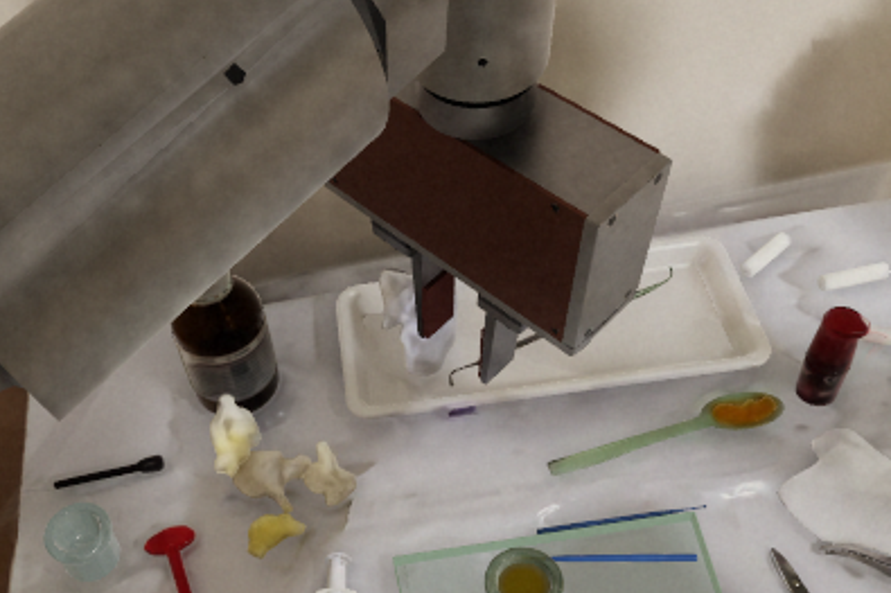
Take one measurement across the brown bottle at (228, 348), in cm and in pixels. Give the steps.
Real size ≈ 5.3 cm
Edge pixels: (183, 365), (270, 334)
Size in the image = √((270 - 183)² + (365 - 334)²) = 92 px
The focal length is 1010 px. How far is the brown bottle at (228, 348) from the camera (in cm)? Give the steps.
Distance = focal length × real size / size in the image = 1010 × 5.3 / 92 = 58.2 cm
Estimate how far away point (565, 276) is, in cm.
39.1
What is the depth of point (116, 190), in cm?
20.0
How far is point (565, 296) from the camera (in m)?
0.400
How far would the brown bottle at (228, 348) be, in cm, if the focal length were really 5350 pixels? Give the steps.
Distance = focal length × real size / size in the image = 5350 × 5.3 / 92 = 308.2 cm
